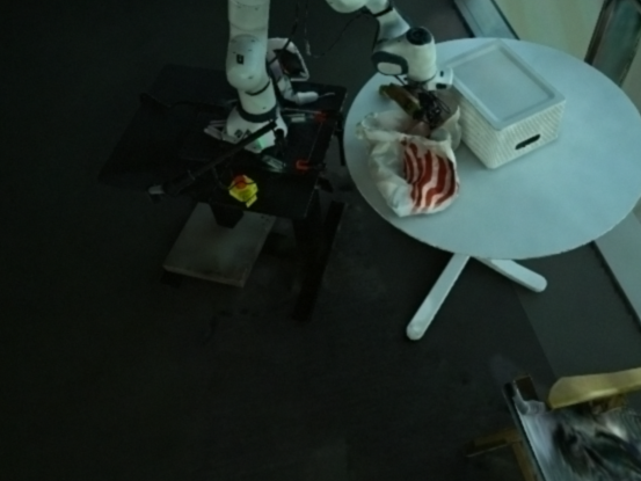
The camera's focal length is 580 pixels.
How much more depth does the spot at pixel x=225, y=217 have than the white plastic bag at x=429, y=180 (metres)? 0.79 metres
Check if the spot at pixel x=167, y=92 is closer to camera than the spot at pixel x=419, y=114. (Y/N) N
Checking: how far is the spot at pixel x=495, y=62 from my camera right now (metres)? 1.90 metres
